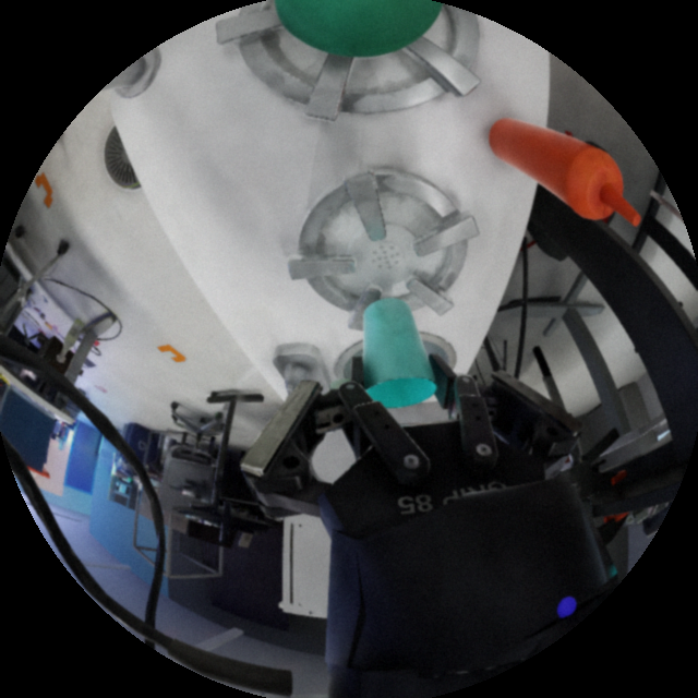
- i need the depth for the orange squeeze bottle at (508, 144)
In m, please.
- About 0.083 m
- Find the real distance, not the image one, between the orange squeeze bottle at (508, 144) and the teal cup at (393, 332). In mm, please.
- About 139 mm
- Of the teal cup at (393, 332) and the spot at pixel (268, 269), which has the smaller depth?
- The teal cup at (393, 332)
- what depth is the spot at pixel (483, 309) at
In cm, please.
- About 23.3 cm
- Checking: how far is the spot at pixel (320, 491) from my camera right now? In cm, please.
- About 7.3 cm
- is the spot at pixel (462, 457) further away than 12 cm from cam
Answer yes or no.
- No
